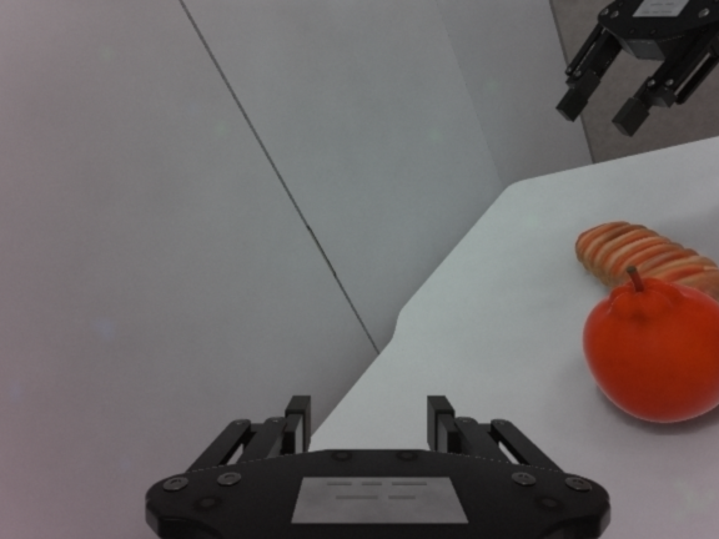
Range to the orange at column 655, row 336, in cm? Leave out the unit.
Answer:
22.2
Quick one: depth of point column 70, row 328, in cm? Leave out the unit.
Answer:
28.5
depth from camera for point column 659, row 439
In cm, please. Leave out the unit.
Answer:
23.8
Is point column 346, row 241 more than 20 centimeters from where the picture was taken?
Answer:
yes
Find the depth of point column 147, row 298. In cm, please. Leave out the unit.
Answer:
31.9
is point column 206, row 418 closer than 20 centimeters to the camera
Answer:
no
